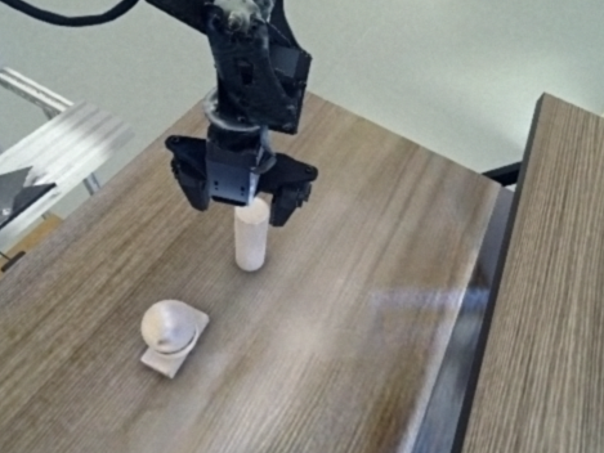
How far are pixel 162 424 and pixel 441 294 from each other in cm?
29.8

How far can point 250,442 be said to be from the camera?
31.9 cm

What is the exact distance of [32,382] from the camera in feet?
1.053

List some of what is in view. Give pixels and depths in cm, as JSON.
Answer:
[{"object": "wooden cylinder", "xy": [253, 225], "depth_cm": 32.5}, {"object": "flat wooden block", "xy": [170, 364], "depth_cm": 32.7}, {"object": "wooden ball", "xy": [162, 323], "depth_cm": 29.7}]

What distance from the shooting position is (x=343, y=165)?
0.495m

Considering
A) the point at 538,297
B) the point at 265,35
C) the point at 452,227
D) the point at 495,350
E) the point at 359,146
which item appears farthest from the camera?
the point at 359,146

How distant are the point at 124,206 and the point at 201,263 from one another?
11.0 cm

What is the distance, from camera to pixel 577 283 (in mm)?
283

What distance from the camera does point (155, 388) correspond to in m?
0.331

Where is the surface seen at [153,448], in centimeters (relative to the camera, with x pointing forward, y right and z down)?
(30.7, -11.9, 17.9)

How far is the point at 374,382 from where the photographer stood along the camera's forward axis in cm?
35.7

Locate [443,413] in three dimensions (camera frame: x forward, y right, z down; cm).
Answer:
(34.5, 12.8, 17.0)

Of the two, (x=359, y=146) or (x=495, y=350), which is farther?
(x=359, y=146)

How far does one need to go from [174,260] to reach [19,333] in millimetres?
143

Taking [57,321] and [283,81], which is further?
[57,321]

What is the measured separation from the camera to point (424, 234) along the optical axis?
454 millimetres

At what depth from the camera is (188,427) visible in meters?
0.318

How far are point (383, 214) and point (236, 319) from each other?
213 mm
